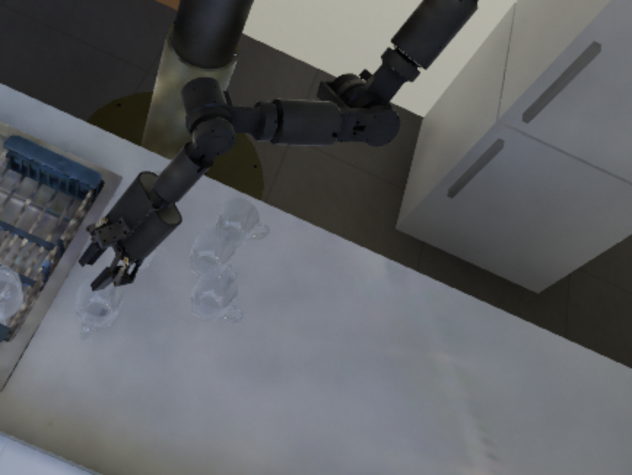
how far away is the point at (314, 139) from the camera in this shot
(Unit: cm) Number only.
98.0
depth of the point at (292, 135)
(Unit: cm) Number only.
95.8
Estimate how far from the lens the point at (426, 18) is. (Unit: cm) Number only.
101.2
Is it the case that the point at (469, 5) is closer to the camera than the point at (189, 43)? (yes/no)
Yes.
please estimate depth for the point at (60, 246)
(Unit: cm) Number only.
120.7
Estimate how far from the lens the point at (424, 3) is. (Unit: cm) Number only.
102.1
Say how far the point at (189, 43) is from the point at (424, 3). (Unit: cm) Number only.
50.4
